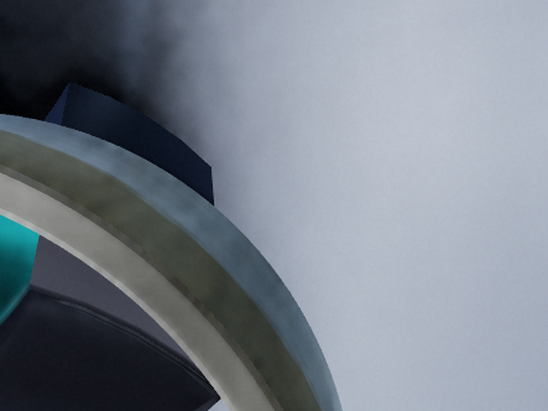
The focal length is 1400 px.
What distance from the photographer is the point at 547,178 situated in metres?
0.18

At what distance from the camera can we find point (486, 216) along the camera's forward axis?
18.7 cm

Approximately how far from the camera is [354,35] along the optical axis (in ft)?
0.57

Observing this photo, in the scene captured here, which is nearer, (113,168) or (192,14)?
(113,168)

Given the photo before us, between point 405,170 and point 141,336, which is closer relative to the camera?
point 141,336

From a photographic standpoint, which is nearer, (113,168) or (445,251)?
(113,168)

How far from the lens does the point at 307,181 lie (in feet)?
0.60

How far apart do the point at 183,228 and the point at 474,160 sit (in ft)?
0.23

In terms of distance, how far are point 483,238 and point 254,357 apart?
0.09m

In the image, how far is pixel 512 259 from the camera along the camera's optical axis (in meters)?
0.19

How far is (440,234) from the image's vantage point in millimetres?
188

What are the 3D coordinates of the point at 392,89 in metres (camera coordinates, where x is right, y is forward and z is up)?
(0.015, 0.178, 0.015)

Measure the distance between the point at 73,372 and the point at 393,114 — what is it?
0.07 meters

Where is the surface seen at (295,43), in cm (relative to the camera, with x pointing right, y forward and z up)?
(0.3, 17.5, 2.0)

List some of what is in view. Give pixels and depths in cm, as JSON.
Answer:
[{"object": "tape roll", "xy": [231, 346], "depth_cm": 10.2}]

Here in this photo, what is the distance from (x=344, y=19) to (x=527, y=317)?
0.05 m

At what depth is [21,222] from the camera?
0.334 feet

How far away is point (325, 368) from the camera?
0.480ft
